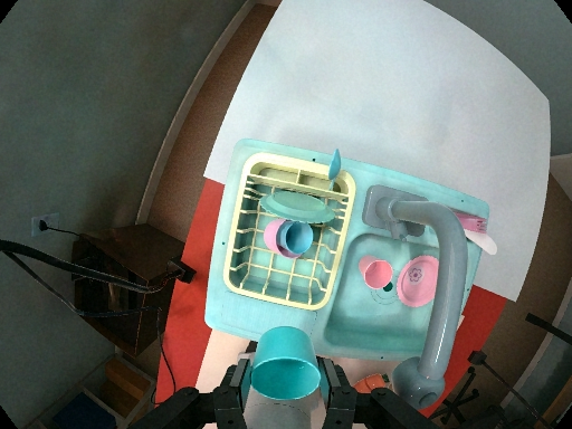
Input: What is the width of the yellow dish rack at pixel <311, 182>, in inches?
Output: Roughly 5.5 inches.
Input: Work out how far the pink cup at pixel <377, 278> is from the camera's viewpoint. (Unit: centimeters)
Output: It's 32.0 centimeters away.
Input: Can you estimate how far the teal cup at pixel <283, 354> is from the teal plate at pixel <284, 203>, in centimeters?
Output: Estimated: 16.3 centimeters.
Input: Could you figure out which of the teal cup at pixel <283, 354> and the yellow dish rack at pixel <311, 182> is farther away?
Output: The more distant is the yellow dish rack.
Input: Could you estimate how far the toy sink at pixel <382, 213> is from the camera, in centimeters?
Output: That's 24.1 centimeters.
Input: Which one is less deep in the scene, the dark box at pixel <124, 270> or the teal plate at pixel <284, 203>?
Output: The teal plate is nearer.
